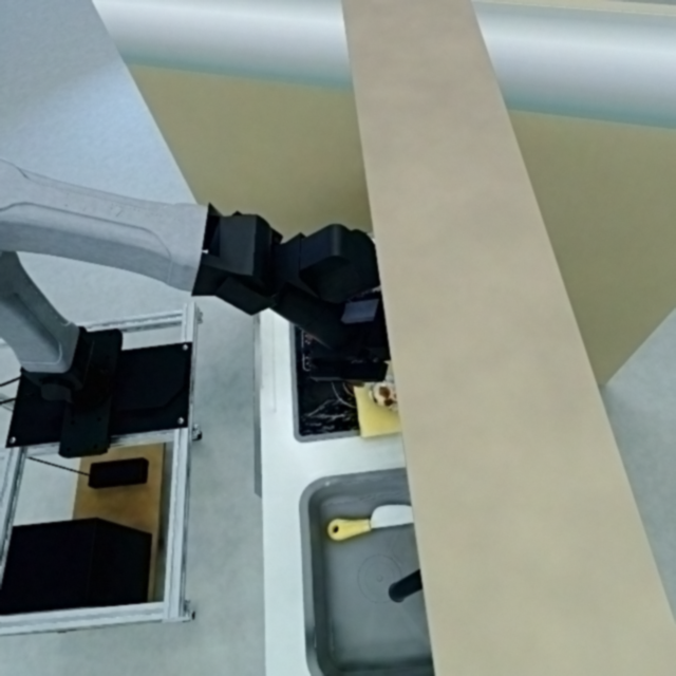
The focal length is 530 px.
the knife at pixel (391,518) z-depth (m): 0.717
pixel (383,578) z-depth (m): 0.699
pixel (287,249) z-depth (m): 0.496
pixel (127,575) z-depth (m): 1.133
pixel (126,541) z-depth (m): 1.146
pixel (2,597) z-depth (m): 0.998
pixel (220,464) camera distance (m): 1.429
